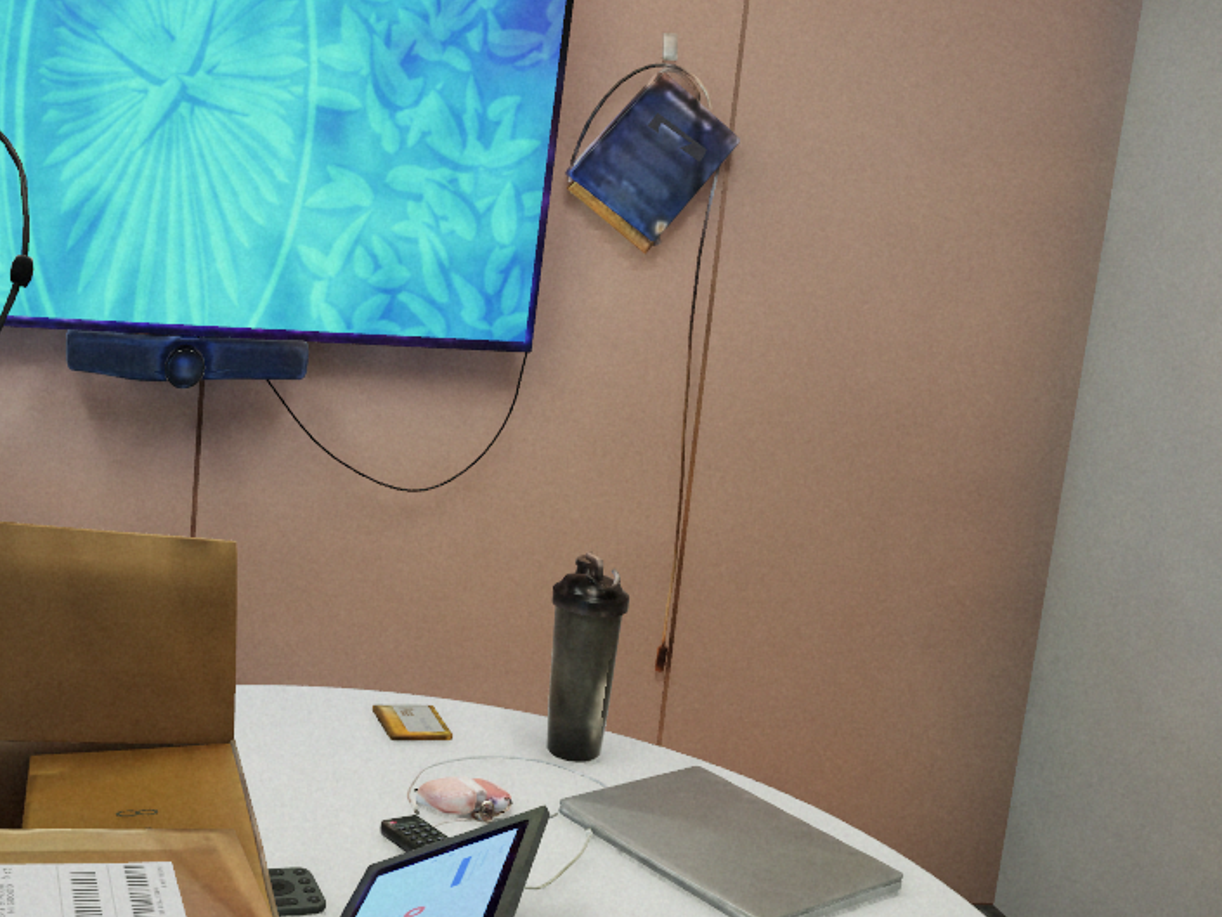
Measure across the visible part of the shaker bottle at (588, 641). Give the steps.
True size: about 25.7 cm
Edge pixels: (584, 762), (592, 551)
Size in pixels = sqrt((592 - 584)^2 + (762 - 551)^2) = 211 px
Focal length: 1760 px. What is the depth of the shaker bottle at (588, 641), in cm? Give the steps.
Distance = focal length * true size / size in pixels = 1760 * 25.7 / 211 = 214.4 cm
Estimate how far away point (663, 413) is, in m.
3.117
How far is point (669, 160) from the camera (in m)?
2.973
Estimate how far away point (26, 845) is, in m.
1.212
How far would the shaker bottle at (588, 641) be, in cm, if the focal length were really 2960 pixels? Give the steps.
Distance = focal length * true size / size in pixels = 2960 * 25.7 / 211 = 360.5 cm
